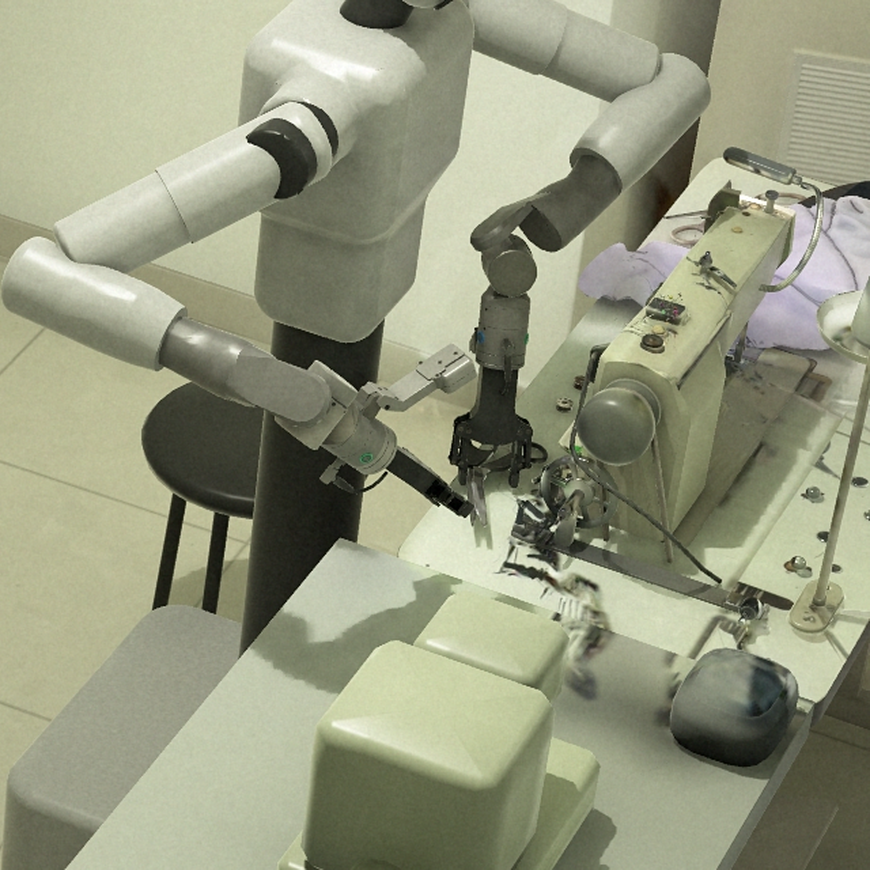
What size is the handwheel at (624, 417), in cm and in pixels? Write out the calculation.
Actual size ≈ 10.2 cm
Edges: (588, 453), (652, 390)
Size in the image = √((652 − 588)² + (453 − 390)²) = 90 px
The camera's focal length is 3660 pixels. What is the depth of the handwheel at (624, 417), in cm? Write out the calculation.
Depth = focal length × actual size ÷ size in the image = 3660 × 10.2 ÷ 90 = 414.8 cm
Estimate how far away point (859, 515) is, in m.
4.304
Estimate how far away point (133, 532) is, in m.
5.520
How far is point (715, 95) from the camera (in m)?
5.691
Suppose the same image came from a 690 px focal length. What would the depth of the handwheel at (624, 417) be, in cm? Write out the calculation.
Depth = focal length × actual size ÷ size in the image = 690 × 10.2 ÷ 90 = 78.2 cm
